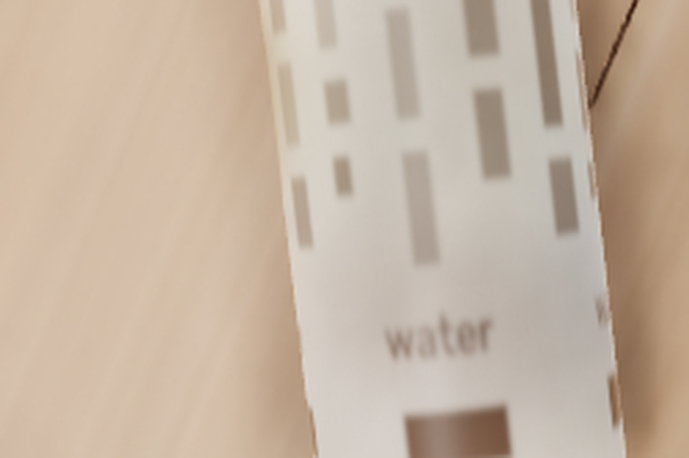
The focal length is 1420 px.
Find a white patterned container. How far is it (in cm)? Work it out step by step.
Position in the image: (465, 437)
Opposite edges: (288, 237), (598, 203)
Size in pixels = √((598 - 288)² + (237 - 203)²) = 312 px
Actual size ≈ 4.7 cm
Distance = focal length × actual size / size in pixels = 1420 × 4.7 / 312 = 21.4 cm
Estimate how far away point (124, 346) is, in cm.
25.0
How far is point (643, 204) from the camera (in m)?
0.249
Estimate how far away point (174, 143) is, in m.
0.248
